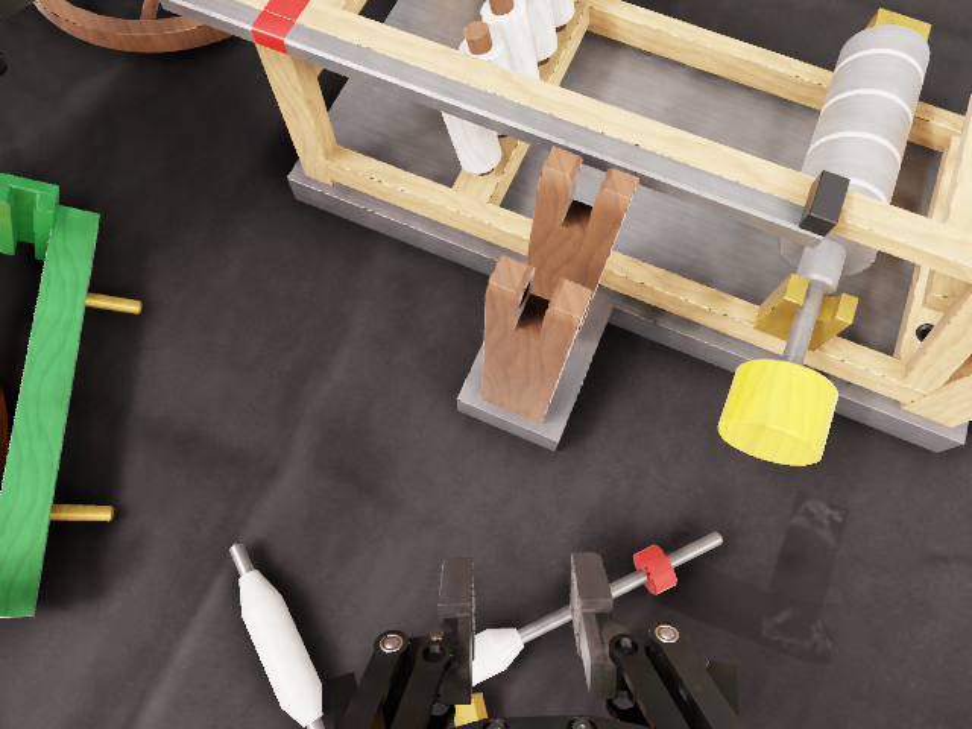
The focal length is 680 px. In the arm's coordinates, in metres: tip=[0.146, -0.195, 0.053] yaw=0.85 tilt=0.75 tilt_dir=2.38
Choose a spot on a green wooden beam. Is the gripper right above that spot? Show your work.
Green wooden beam: pixel (26, 547)
Spot straight below the gripper: (511, 591)
Gap right in the picture ≈ -0.150 m
Gap up in the picture ≈ 0.017 m
Picture right, in the arm's axes = (cos(yaw), sin(yaw)) = (cos(0.85), sin(0.85)) = (0.660, 0.751)
Picture up, in the arm's axes = (-sin(yaw), cos(yaw)) = (-0.751, 0.660)
Move = gap right · picture right + gap up · picture up = -0.150 · (0.660, 0.751) + 0.017 · (-0.751, 0.660) = (-0.112, -0.101) m
New position = tip + move = (0.146, -0.195) + (-0.112, -0.101) = (0.034, -0.296) m
Length of the move = √((-0.112)² + (-0.101)²) = 0.151 m
Lined up (within 0.02 m)? 0.151 ≥ 0.02, so no
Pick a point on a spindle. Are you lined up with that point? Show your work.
Spindle: pixel (293, 658)
Spot straight below the gripper: (511, 591)
Gap right in the picture ≈ -0.068 m
Gap up in the picture ≈ -0.017 m
Picture right, in the arm's axes = (cos(yaw), sin(yaw)) = (cos(0.85), sin(0.85)) = (0.660, 0.751)
Picture up, in the arm's axes = (-sin(yaw), cos(yaw)) = (-0.751, 0.660)
Move = gap right · picture right + gap up · picture up = -0.068 · (0.660, 0.751) + (-0.017) · (-0.751, 0.660) = (-0.032, -0.062) m
New position = tip + move = (0.146, -0.195) + (-0.032, -0.062) = (0.114, -0.257) m
Length of the move = √((-0.032)² + (-0.062)²) = 0.070 m
Lined up (within 0.02 m)? 0.070 ≥ 0.02, so no
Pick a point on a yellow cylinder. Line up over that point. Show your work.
Yellow cylinder: pixel (796, 406)
Spot straight below the gripper: (511, 591)
Gap right in the picture ≈ 0.075 m
Gap up in the picture ≈ 0.043 m
Picture right, in the arm's axes = (cos(yaw), sin(yaw)) = (cos(0.85), sin(0.85)) = (0.660, 0.751)
Picture up, in the arm's axes = (-sin(yaw), cos(yaw)) = (-0.751, 0.660)
Move = gap right · picture right + gap up · picture up = 0.075 · (0.660, 0.751) + 0.043 · (-0.751, 0.660) = (0.017, 0.085) m
New position = tip + move = (0.146, -0.195) + (0.017, 0.085) = (0.163, -0.110) m
Length of the move = √(0.017² + 0.085²) = 0.087 m
Lined up already (within 0.02 m)? 0.087 ≥ 0.02, so no
